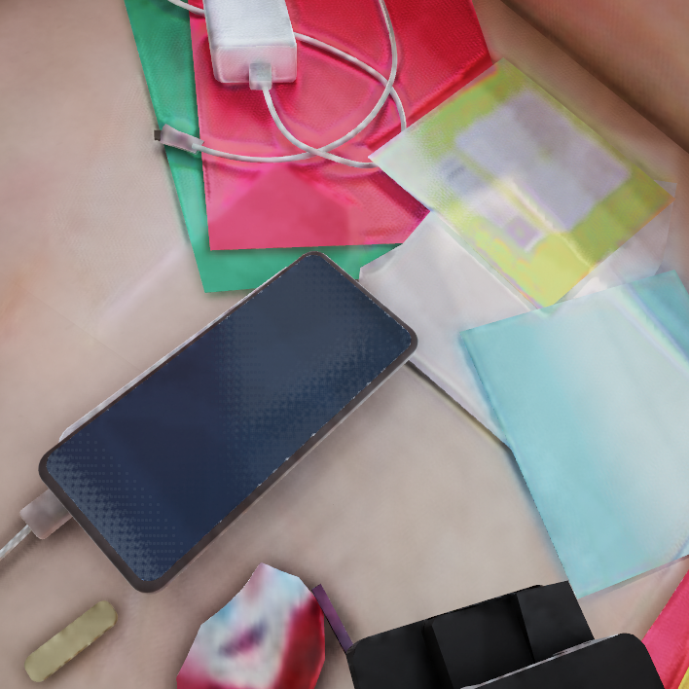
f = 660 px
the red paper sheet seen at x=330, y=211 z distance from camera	40.4 cm
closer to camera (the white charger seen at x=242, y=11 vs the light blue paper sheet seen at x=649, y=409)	the light blue paper sheet
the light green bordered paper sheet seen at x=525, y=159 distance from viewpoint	43.5 cm
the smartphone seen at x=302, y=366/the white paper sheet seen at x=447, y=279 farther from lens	the white paper sheet
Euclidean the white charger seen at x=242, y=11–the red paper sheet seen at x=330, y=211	15.6 cm
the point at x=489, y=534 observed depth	32.5 cm
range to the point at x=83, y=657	28.5 cm
